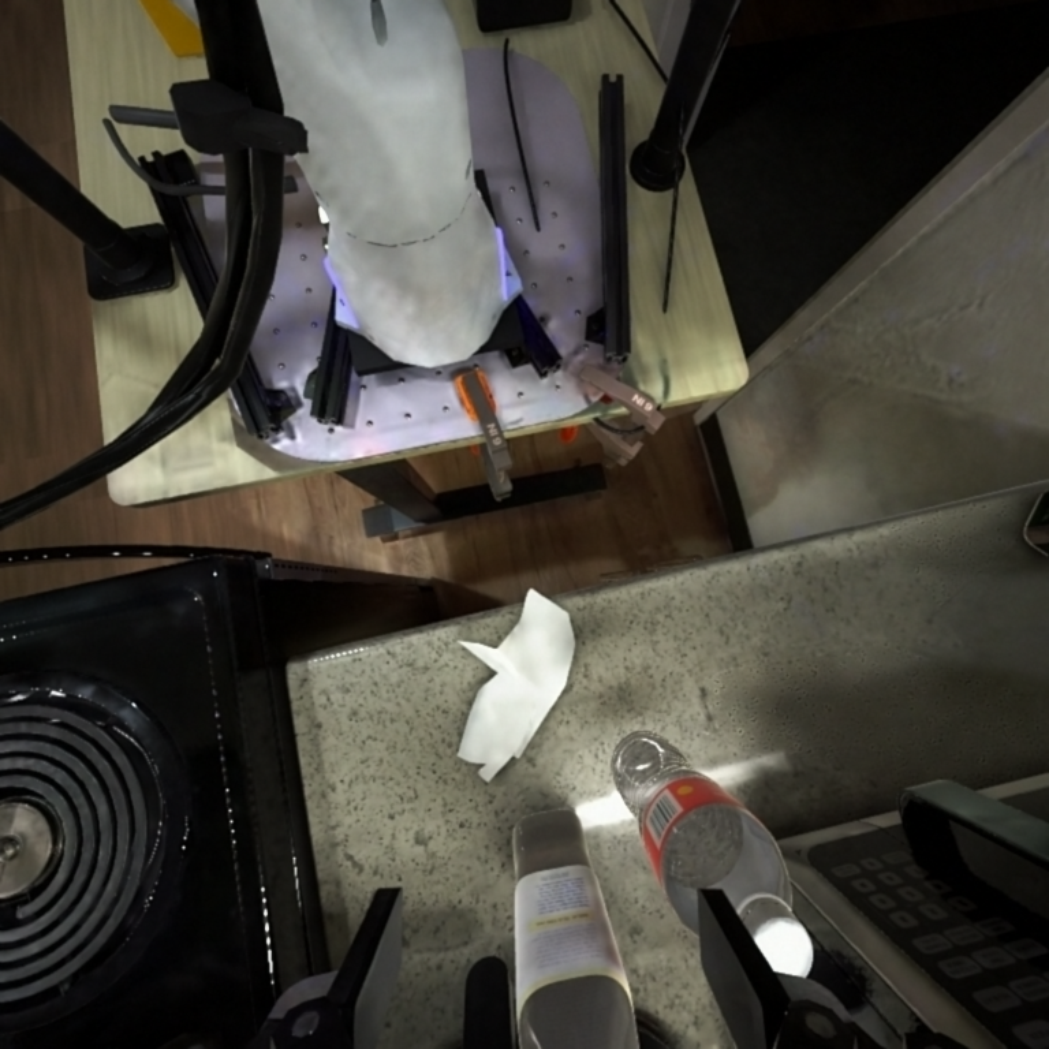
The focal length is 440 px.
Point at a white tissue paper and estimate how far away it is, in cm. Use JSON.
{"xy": [508, 724], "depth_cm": 36.5}
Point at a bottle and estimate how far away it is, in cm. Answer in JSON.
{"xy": [566, 937], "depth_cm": 23.5}
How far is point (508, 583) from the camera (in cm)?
125.0
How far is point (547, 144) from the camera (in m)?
0.501
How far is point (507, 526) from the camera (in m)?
1.274
